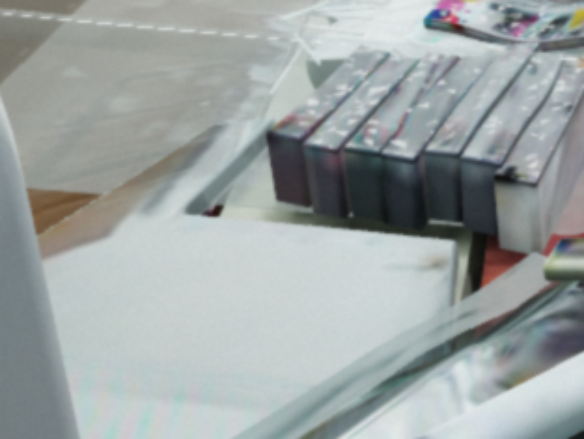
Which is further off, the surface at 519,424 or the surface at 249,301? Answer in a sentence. The surface at 249,301 is the more distant one.
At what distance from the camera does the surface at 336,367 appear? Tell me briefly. About 1.24 meters.
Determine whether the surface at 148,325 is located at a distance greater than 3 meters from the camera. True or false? False
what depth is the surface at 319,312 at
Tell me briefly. 1.29 meters or so.
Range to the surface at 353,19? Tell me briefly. Close to 1.63 meters.
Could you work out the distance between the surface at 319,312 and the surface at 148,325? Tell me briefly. About 0.12 meters.
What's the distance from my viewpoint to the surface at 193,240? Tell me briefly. Looks like 1.40 meters.
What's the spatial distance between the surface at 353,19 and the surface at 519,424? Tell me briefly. Around 0.66 meters.
